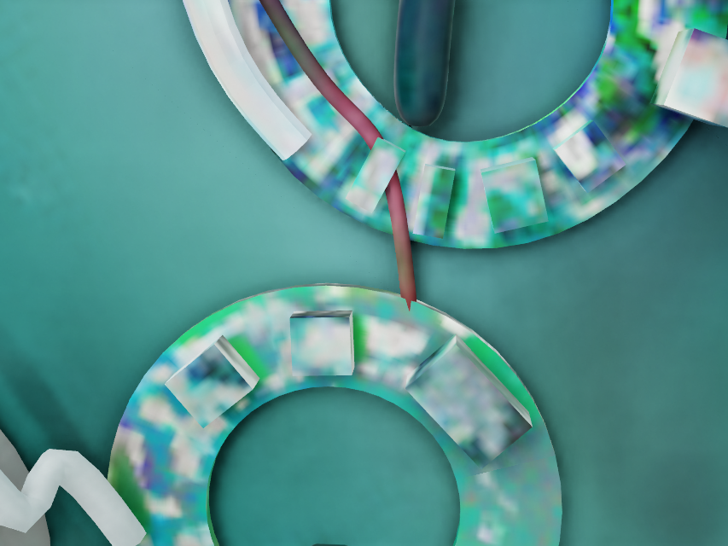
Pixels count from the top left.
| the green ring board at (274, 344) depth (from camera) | 12.4 cm. |
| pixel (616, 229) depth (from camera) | 12.0 cm. |
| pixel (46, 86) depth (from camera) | 12.2 cm. |
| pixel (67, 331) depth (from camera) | 12.8 cm. |
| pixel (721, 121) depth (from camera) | 10.7 cm. |
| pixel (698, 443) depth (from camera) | 12.4 cm. |
